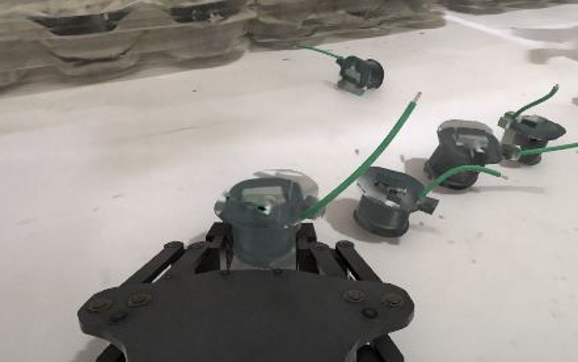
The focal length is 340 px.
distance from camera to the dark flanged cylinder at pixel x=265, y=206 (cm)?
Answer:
13.8 cm
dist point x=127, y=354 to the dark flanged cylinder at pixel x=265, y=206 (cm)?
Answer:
7.3 cm
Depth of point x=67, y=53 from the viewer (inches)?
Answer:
13.2 in
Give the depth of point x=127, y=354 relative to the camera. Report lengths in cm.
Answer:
7.7 cm
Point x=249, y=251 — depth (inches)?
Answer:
5.9 in
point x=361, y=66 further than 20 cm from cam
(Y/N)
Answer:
Y
